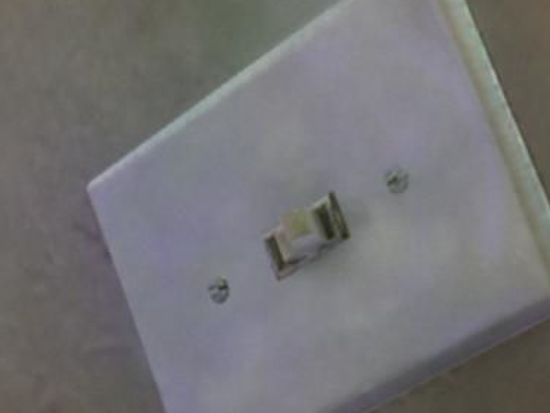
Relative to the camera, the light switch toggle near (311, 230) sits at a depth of 41.6 cm.
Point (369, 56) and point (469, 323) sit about 6.0 cm from each other.
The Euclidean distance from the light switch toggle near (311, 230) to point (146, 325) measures 6.9 cm.
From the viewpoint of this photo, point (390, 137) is 41.3 cm away.
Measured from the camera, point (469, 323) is 39.9 cm away.
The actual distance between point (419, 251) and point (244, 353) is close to 5.9 cm.
